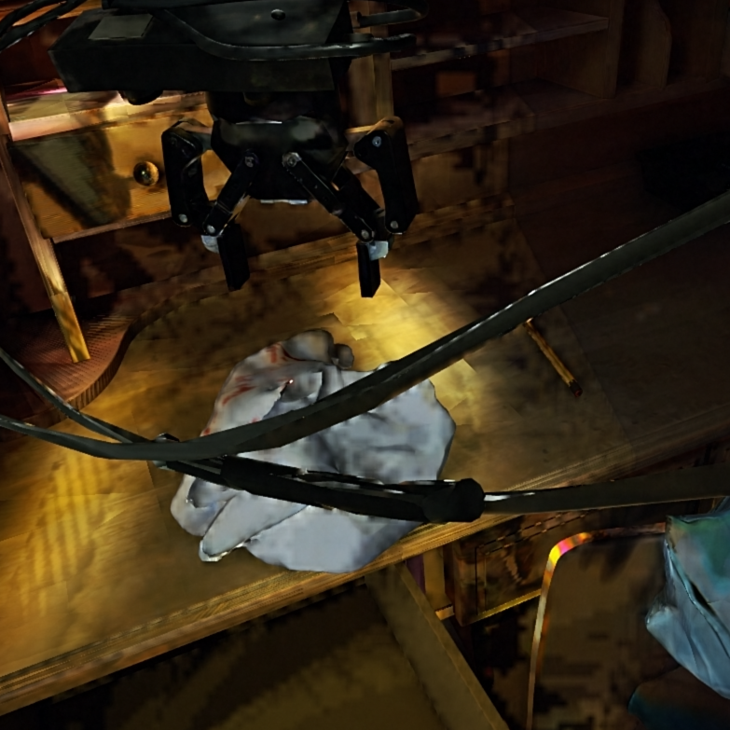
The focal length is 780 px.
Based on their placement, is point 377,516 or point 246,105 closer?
point 377,516

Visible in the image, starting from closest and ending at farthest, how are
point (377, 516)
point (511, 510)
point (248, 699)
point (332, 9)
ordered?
point (511, 510) < point (377, 516) < point (332, 9) < point (248, 699)

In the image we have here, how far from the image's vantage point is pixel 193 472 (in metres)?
0.182

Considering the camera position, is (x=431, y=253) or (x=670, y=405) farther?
(x=431, y=253)

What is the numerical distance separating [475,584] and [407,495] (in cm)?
53.7

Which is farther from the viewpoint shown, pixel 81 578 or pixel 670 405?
pixel 670 405

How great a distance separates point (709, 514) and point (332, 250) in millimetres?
590

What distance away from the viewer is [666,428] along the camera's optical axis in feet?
2.135

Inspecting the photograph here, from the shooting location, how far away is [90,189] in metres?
0.709

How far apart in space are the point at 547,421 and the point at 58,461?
0.433 metres

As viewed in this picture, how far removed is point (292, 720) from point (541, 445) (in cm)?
31.0

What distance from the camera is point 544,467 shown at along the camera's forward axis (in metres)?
0.624

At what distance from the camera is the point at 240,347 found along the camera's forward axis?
2.714ft

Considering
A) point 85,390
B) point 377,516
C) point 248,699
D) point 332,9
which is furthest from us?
point 85,390

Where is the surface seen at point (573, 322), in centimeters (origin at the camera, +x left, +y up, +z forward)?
(-21.6, 4.4, 80.7)

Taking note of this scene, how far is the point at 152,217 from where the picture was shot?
760mm

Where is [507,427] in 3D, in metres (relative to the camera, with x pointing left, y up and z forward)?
(-0.124, -0.054, 0.672)

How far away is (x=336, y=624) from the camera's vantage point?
712 millimetres

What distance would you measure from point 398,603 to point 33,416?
0.377 metres

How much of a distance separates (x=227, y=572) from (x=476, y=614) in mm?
235

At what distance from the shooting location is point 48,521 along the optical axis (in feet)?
2.052

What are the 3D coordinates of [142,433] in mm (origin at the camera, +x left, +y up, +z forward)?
(204, -63, 715)

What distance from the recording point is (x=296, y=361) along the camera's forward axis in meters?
0.645
